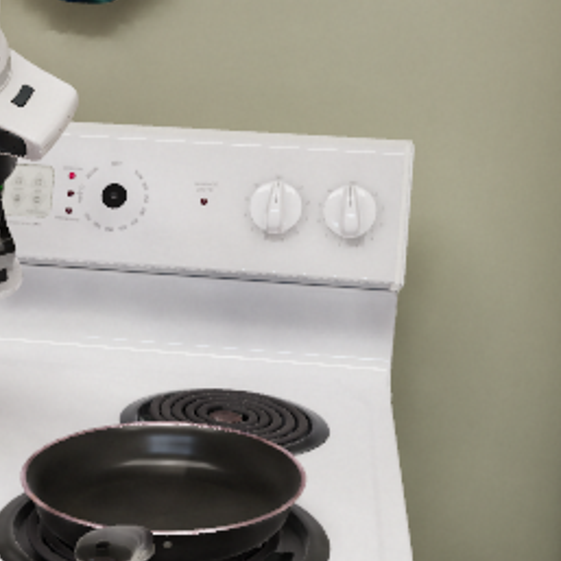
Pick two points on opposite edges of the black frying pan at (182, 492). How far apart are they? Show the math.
Actual size ≈ 19.7 cm
Edges: (28, 497), (303, 489)
Apparent size = √((303 - 28)² + (497 - 489)²) = 275 px
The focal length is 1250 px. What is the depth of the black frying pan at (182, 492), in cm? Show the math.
Depth = focal length × actual size / apparent size = 1250 × 19.7 / 275 = 89.5 cm
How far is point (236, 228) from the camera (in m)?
1.231
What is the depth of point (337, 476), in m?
1.041
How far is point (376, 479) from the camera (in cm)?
103.1
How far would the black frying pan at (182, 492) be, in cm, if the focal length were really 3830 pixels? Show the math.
Depth = focal length × actual size / apparent size = 3830 × 19.7 / 275 = 274.4 cm
